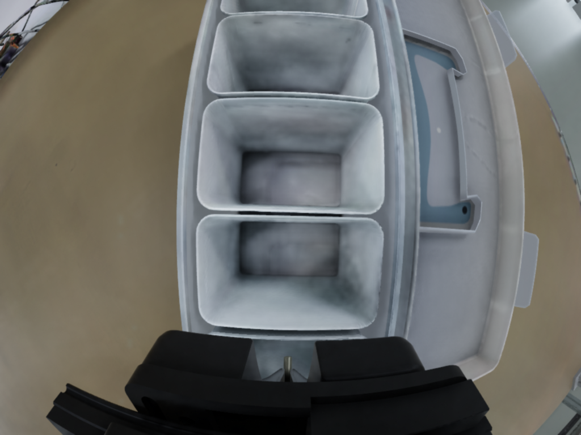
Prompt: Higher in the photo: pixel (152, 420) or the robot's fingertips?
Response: The robot's fingertips are higher in the photo.

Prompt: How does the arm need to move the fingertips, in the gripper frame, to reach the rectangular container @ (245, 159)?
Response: I'd say 3.7cm left, 11.9cm up and 10.8cm forward.

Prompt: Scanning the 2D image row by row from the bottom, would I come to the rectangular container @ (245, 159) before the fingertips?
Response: No.

